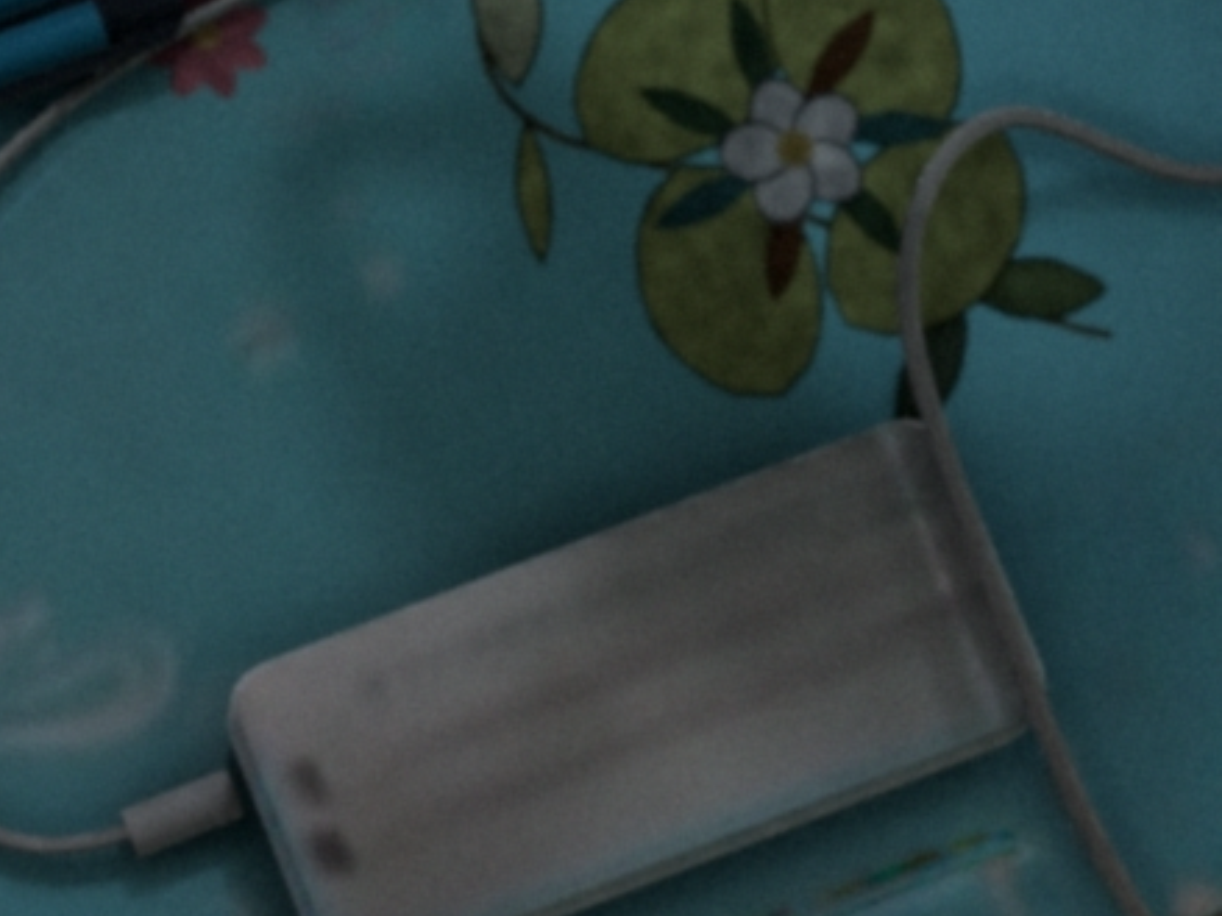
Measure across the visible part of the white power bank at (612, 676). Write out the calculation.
Physical span: about 6.7 cm
Edges: (562, 545), (687, 868)
Apparent span = sqrt((687 - 562)^2 + (868 - 545)^2) = 346 px
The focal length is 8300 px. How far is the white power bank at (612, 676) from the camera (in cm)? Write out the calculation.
Distance = focal length * physical span / apparent span = 8300 * 6.7 / 346 = 160.7 cm
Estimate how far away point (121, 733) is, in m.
1.636
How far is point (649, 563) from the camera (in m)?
1.614
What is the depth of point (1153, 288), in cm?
165.3
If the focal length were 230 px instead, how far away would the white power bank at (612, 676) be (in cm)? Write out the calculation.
Distance = focal length * physical span / apparent span = 230 * 6.7 / 346 = 4.5 cm
